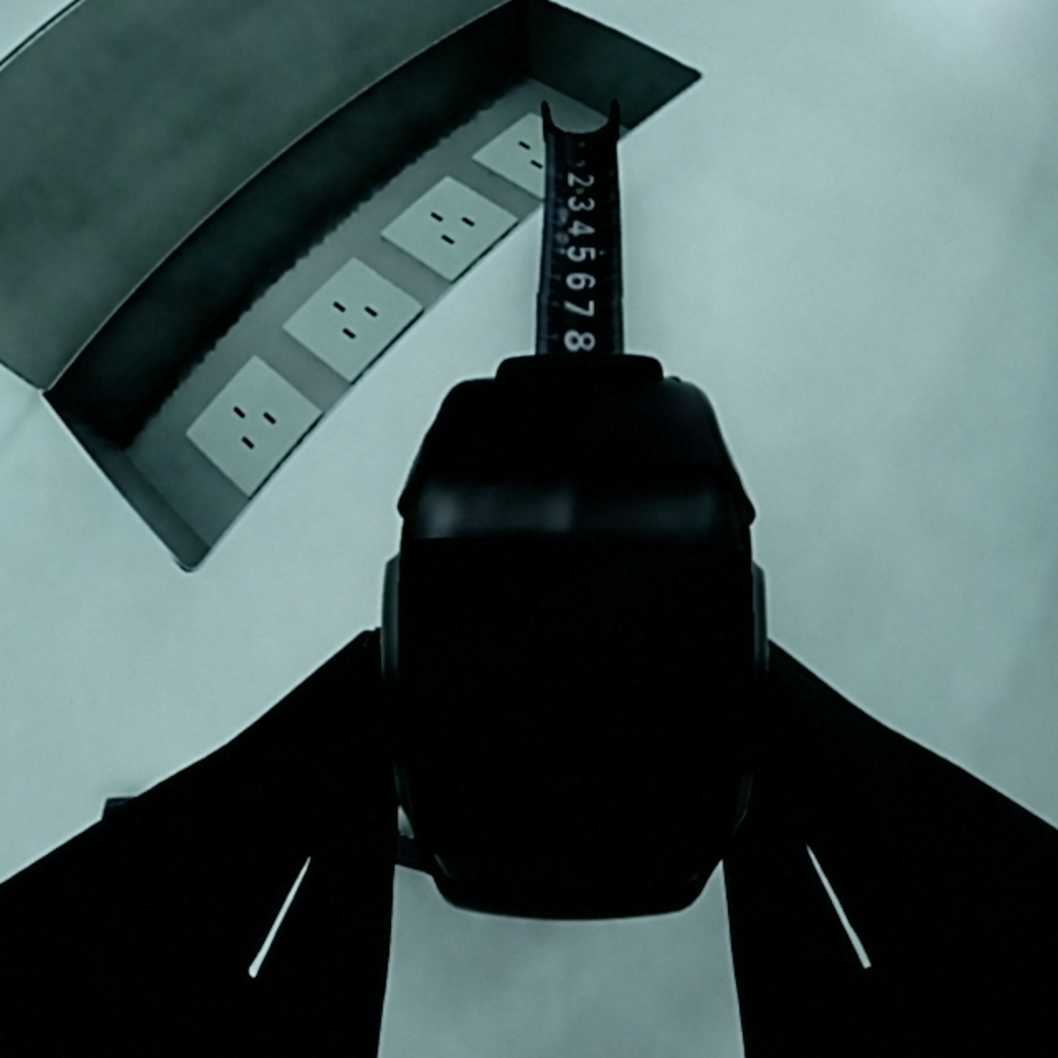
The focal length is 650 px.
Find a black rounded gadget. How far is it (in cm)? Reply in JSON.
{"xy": [628, 507], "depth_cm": 6.9}
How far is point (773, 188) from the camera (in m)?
0.225
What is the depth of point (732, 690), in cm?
6.2
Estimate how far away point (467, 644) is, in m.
0.062
